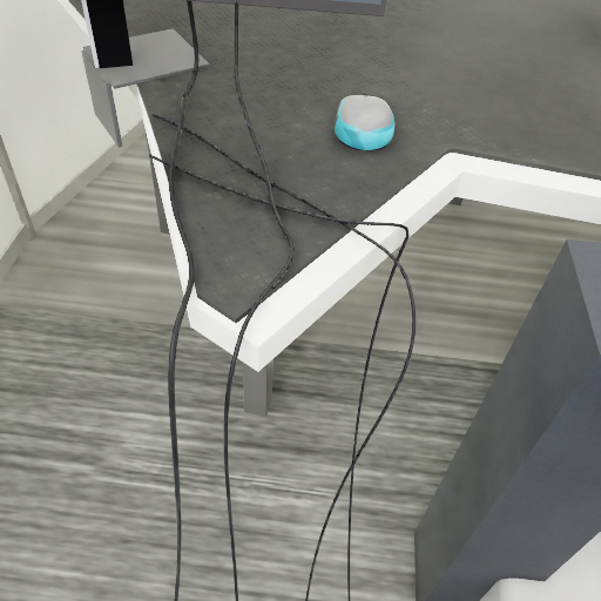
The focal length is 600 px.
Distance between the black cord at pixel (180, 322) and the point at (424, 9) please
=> 700 millimeters
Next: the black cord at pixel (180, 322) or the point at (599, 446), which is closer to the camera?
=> the black cord at pixel (180, 322)
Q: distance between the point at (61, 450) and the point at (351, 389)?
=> 618 millimeters
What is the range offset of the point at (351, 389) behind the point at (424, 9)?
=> 426 millimeters
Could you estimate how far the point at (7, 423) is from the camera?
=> 1241 millimeters
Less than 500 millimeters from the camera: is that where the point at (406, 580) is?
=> no
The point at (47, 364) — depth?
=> 1343 millimeters
